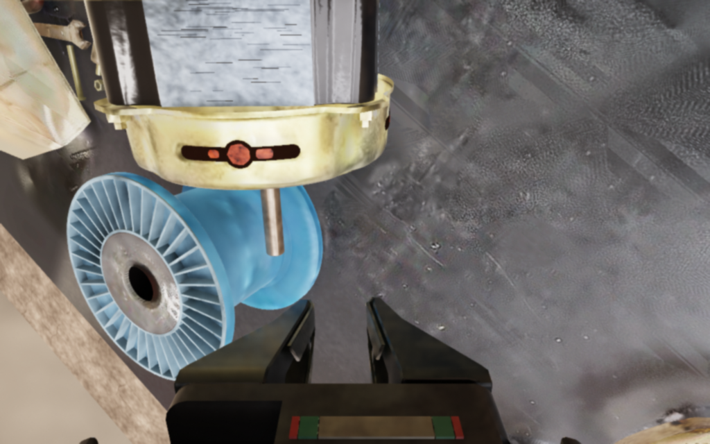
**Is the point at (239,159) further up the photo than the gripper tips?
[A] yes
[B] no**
A

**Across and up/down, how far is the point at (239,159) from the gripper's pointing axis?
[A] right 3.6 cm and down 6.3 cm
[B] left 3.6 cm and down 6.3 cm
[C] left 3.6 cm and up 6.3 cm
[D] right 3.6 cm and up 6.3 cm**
C

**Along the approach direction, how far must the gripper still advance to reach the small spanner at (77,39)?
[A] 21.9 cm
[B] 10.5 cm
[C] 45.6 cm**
A

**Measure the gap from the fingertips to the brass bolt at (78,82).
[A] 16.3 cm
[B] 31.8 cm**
B

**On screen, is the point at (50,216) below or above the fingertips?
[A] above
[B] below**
A

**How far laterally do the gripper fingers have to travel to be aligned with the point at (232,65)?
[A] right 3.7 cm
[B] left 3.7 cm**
B

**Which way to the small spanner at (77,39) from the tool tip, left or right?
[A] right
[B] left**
B

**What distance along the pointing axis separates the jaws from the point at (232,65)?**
1.2 cm.

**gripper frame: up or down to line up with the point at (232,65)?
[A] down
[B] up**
B

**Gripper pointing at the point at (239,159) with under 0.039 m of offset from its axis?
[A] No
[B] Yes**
A

